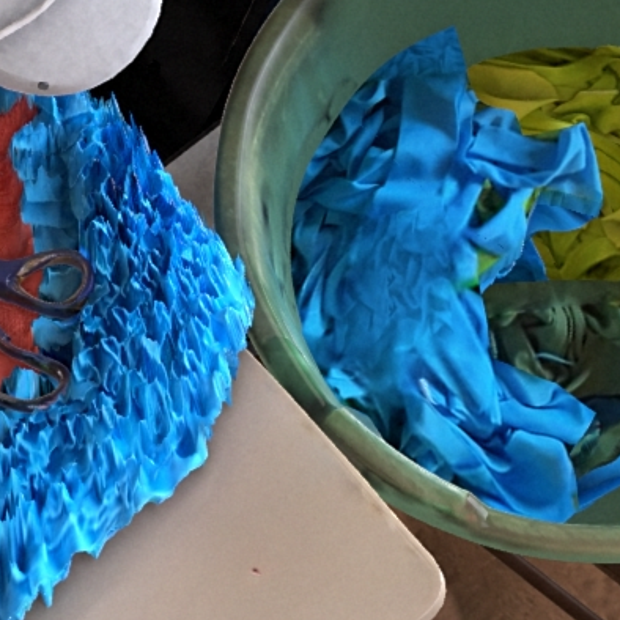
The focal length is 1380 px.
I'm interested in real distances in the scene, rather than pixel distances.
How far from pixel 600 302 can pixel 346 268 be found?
0.193m

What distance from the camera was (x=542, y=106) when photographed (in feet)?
3.723

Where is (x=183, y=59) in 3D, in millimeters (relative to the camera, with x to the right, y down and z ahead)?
(-138, -275, 1530)

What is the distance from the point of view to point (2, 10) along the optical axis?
578 mm

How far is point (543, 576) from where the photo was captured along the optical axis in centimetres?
133.7

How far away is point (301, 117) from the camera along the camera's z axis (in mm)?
1068

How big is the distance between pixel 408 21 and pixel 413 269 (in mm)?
222

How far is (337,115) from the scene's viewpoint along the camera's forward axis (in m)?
1.118

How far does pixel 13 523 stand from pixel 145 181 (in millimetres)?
232

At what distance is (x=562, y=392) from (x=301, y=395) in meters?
0.214

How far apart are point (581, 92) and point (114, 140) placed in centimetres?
42.6

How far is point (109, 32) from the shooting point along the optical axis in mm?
598

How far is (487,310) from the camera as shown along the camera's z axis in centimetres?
105.0

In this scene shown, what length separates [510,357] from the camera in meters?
1.035

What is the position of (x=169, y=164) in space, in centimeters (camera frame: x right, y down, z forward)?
(-14.0, -14.5, 138.9)

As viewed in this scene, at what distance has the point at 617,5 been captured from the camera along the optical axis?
44.91 inches

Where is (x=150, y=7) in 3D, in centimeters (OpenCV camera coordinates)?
(-6.9, -13.1, 60.3)

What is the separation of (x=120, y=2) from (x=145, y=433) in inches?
11.64
